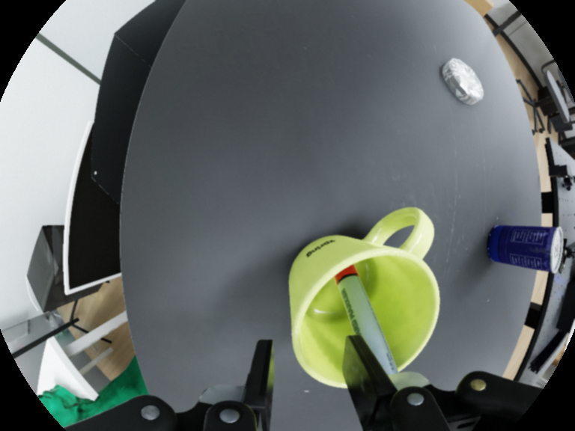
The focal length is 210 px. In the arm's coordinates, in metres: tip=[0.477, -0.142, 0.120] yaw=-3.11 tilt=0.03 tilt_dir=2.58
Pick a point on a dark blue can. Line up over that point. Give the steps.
Dark blue can: at (520, 238)
Spot straight below the gripper: (295, 286)
Gap right in the image ~ 0.260 m
Gap up in the image ~ 0.034 m
Image right, in the arm's axes = (cos(yaw), sin(yaw)) = (cos(-3.11), sin(-3.11)) = (-1.000, -0.032)
Image up, in the arm's axes = (-sin(yaw), cos(yaw)) = (0.032, -1.000)
Move = gap right * image right + gap up * image up = 0.260 * (-1.000, -0.032) + 0.034 * (0.032, -1.000) = (-0.259, -0.042) m
Target = tip + move = (0.477, -0.142) + (-0.259, -0.042) = (0.218, -0.184) m
Distance to move = sqrt((-0.259)**2 + (-0.042)**2) = 0.262 m
Lined up to begin with (within 0.02 m)? 0.262 >= 0.02, so no
